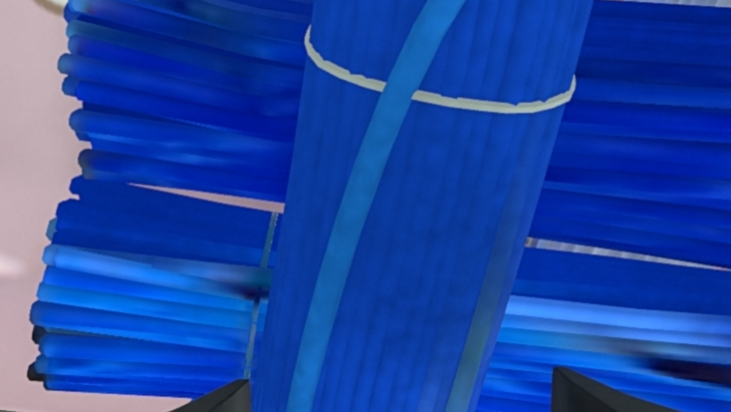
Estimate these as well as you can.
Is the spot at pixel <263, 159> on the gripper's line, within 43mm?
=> no
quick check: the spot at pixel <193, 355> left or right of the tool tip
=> left
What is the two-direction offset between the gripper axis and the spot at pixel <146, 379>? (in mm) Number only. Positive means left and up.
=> [+70, -20]
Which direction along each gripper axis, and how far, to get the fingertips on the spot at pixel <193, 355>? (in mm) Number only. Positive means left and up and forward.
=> [+55, -10, +37]
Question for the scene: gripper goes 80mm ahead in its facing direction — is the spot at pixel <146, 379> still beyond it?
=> no
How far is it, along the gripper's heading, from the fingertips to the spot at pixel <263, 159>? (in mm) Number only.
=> 28
